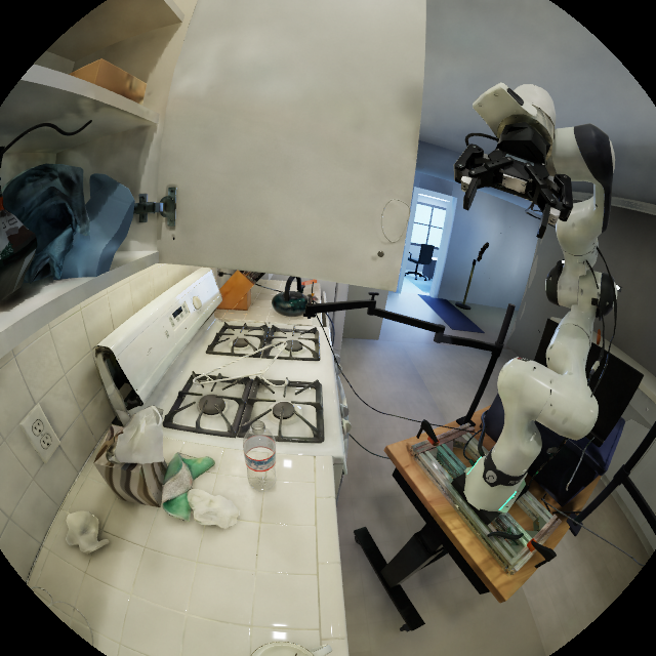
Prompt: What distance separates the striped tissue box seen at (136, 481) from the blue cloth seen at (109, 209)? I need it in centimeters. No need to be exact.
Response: 46cm

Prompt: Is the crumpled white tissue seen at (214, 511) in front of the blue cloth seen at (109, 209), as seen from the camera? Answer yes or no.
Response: No.

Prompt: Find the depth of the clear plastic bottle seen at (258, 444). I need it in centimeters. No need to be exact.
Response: Estimated at 43cm.

